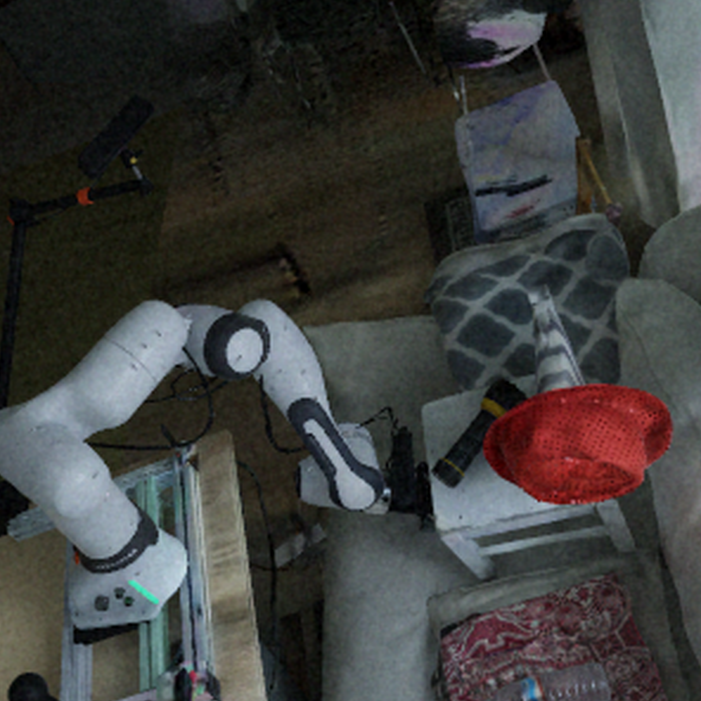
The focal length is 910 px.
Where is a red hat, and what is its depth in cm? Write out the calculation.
Location: (571, 467)
Edges: (483, 444), (669, 444)
Span in the image = 669 - 483 = 186 px
Real span: about 26.0 cm
Distance = focal length * real span / span in the image = 910 * 26.0 / 186 = 127.2 cm
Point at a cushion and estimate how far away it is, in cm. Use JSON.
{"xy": [676, 687], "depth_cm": 140.0}
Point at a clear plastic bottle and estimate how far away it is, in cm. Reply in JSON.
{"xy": [531, 690], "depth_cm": 142.1}
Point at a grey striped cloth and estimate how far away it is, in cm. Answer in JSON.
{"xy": [552, 363], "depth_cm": 132.6}
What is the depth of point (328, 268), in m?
3.257
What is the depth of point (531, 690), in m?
1.421
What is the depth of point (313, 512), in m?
2.585
